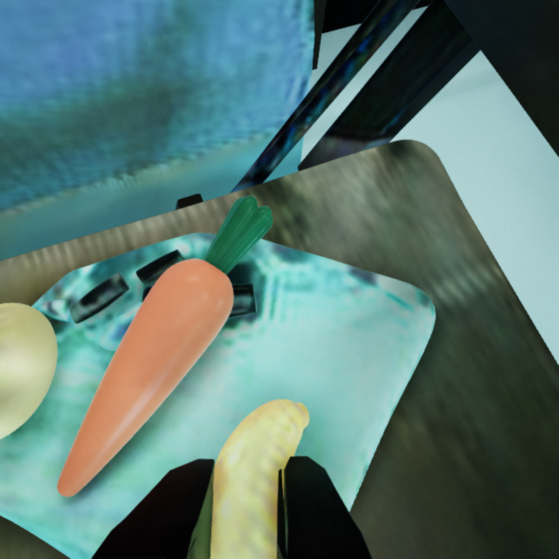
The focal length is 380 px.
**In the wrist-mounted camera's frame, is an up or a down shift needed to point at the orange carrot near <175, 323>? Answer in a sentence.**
From the wrist cam's viewpoint, getting the tool on the orange carrot near <175, 323> means going up.

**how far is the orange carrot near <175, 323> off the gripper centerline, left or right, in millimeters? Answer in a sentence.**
With respect to the gripper tips, the lateral displacement of the orange carrot near <175, 323> is 26mm left.

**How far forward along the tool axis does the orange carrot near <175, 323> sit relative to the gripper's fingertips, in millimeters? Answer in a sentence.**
To be level with the orange carrot near <175, 323>, the gripper must still advance 24mm.

